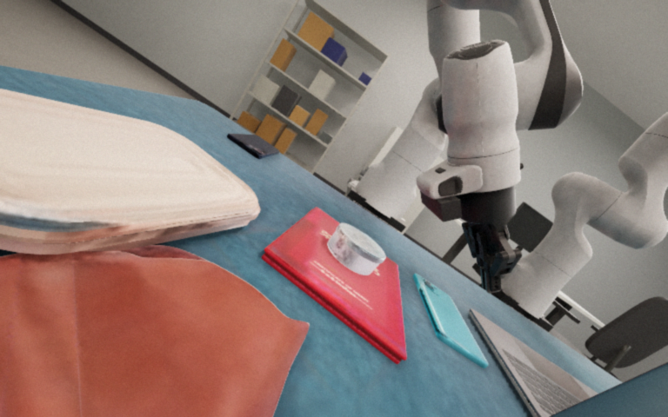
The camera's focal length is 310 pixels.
the small round container at [359, 262] observed depth = 35 centimetres
the red certificate folder at [377, 294] distance to camera = 34 centimetres
Euclidean the lidded food box at [148, 235]–the small round container at [359, 262] = 22 centimetres
closest between the lidded food box at [148, 235] and the light blue smartphone at [450, 330] = the lidded food box
camera range to the surface at [3, 152] = 15 centimetres
